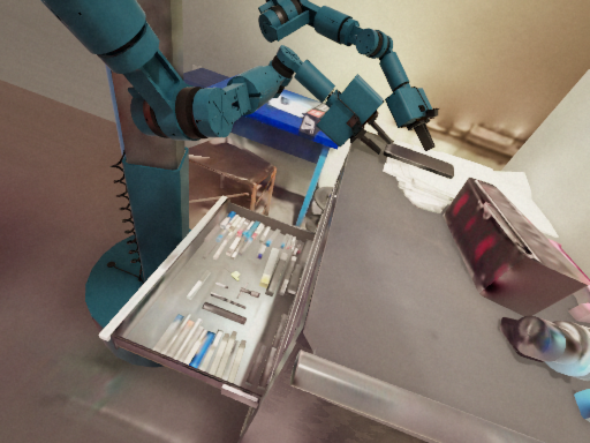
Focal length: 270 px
Weighing the surface at 511,235 against the long grey bar at 319,376 for camera distance, the nearer is the long grey bar at 319,376.
The camera sees the open tool drawer at 183,268 at a depth of 829 mm.
The depth of the surface at 317,113 is 1323 mm.
Weighing the surface at 172,135 against the black phone at 400,155 for camera distance, the nearer is the surface at 172,135.
The straight-line distance between the long grey bar at 319,376 and the black phone at 400,155 is 555 mm.
The distance from the camera to the surface at 227,351 is 668 mm.
Straight-line distance, the surface at 172,135 to the surface at 281,272: 586 mm.
